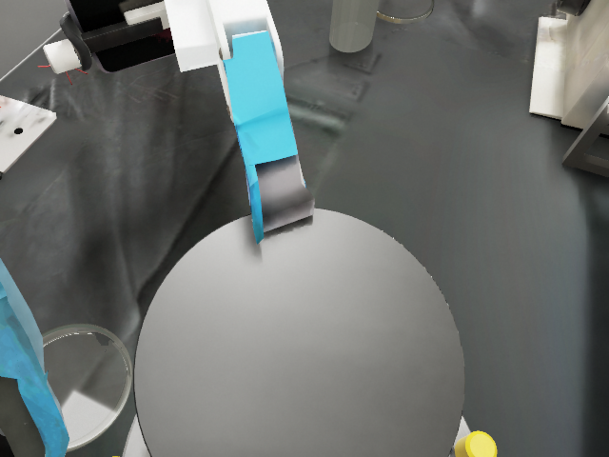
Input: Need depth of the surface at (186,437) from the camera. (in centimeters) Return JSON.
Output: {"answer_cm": 23.4}
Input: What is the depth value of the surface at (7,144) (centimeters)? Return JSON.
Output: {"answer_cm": 49.7}
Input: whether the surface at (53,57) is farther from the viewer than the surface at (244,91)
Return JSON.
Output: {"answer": true}
